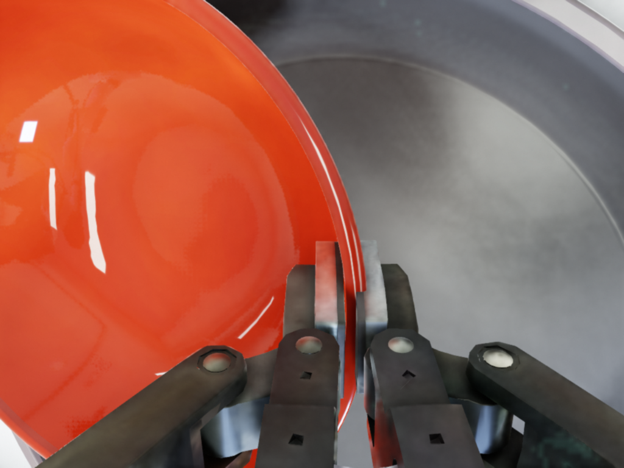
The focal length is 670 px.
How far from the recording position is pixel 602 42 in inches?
6.41

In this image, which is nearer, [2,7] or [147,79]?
[2,7]

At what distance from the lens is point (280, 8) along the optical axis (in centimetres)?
23.9

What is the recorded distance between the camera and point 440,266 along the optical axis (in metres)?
0.26

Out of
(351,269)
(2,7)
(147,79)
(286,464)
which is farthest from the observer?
(147,79)

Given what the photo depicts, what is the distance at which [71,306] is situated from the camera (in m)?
0.25

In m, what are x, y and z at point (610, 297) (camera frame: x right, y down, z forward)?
(0.106, 0.023, 0.239)

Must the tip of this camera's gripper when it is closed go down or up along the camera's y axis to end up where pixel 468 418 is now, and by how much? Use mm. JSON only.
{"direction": "down", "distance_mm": 27}

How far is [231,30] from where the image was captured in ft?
0.47

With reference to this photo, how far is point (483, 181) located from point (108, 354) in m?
0.15

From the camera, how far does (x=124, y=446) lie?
0.364 ft

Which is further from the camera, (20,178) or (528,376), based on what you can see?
(20,178)

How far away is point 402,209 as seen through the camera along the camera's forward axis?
0.26 m

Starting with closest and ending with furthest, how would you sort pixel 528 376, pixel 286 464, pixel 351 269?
pixel 286 464
pixel 528 376
pixel 351 269

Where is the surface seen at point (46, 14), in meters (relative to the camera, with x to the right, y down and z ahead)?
(-0.074, -0.061, 0.187)

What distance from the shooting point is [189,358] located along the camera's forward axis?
130 mm

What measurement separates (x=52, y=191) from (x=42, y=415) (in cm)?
7.8

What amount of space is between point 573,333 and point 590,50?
0.387ft

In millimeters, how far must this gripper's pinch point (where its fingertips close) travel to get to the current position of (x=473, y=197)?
88

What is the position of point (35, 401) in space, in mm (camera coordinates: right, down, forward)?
(-95, 57, 229)

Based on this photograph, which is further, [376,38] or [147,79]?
[376,38]

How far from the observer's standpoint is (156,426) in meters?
0.12

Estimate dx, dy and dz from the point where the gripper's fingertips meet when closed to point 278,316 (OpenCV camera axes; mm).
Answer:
(-20, 18, 44)

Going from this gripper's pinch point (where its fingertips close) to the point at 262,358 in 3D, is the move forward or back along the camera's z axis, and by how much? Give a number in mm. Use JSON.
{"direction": "back", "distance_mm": 41}

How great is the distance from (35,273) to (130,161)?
5.5 cm

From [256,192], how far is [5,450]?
1.024ft
